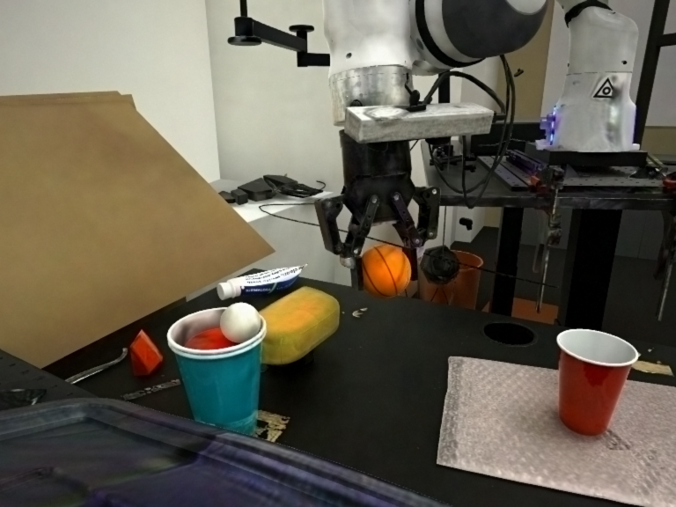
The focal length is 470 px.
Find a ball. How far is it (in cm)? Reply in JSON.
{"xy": [248, 323], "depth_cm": 45.2}
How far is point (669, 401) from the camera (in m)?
0.539
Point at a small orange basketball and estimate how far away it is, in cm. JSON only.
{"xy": [378, 279], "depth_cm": 49.8}
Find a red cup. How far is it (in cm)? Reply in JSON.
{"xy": [589, 404], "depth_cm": 46.6}
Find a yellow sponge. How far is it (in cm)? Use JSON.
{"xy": [311, 323], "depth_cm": 58.1}
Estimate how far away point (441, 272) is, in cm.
117.2
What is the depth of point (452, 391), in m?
0.562
